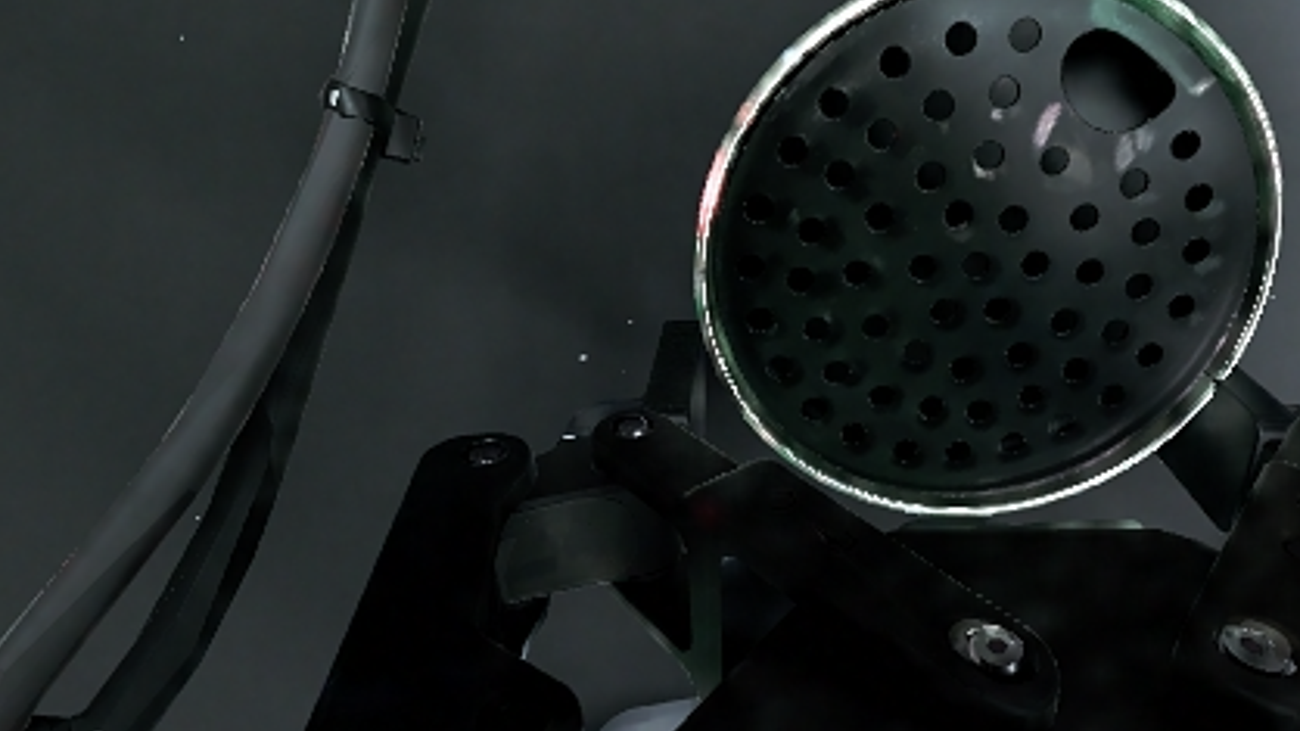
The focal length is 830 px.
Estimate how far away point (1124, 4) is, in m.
0.114
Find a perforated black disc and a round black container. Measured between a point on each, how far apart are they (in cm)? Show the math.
Perforated black disc: pixel (891, 284), depth ≈ 13.0 cm
Round black container: pixel (788, 66), depth ≈ 11.2 cm
Offset across the image ≈ 3.3 cm
Depth offset = 13.0 − 11.2 = 1.8 cm
Distance = √(offset across the image² + depth offset²) = √(3.3² + 1.8²) = 3.8 cm
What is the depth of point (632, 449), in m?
0.108
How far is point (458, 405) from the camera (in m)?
0.174
